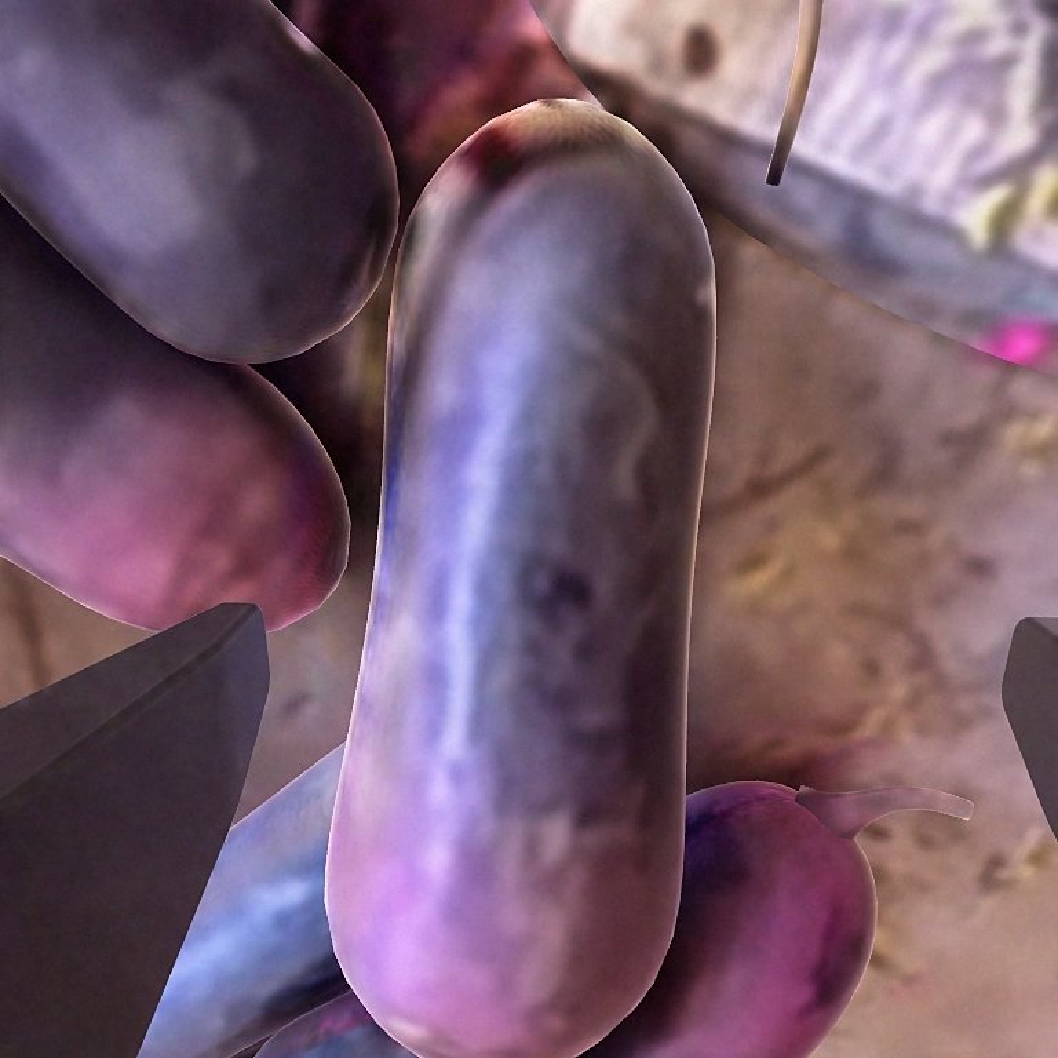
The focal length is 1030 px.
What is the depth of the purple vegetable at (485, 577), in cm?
18.7
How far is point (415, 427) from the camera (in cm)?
18.0
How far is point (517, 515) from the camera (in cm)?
17.4
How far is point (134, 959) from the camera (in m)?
0.082
